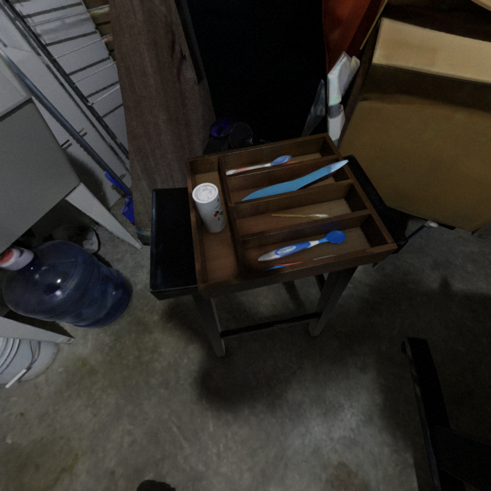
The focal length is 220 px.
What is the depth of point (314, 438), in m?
0.791
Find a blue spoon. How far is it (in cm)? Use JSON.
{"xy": [333, 236], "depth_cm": 39.3}
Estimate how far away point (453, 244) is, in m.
1.125
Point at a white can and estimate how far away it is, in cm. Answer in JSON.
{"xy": [213, 222], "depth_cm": 38.3}
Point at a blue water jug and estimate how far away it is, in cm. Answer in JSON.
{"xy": [74, 294], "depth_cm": 74.4}
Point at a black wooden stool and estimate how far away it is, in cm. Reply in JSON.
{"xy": [170, 266], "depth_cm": 38.4}
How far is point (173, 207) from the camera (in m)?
0.449
